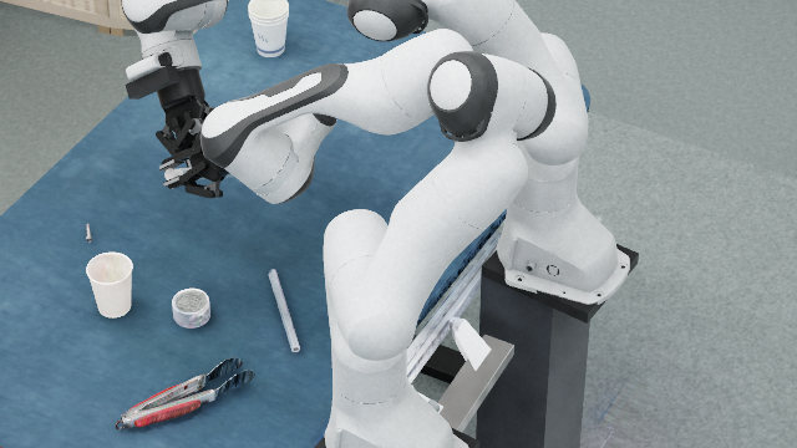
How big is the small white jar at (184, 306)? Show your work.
Real size ≈ 6.2 cm
Edge pixels: (171, 306), (210, 306)
Size in the image = 210 - 171 = 39 px
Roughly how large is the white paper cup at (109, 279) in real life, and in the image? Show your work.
Real size ≈ 10.5 cm
Edge pixels: (109, 252), (109, 317)
Size in the image = 317 - 252 = 65 px
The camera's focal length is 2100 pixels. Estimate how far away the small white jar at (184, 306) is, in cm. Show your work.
Distance from the camera = focal length × real size / size in the image = 2100 × 6.2 / 39 = 333.8 cm
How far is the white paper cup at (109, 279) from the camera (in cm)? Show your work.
Distance from the camera = focal length × real size / size in the image = 2100 × 10.5 / 65 = 339.2 cm
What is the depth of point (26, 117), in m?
4.970
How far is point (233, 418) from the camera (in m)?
3.268
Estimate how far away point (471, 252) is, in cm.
355.1
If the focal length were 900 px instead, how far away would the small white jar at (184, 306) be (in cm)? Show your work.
Distance from the camera = focal length × real size / size in the image = 900 × 6.2 / 39 = 143.1 cm
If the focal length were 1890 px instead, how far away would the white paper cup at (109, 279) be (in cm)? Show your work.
Distance from the camera = focal length × real size / size in the image = 1890 × 10.5 / 65 = 305.3 cm
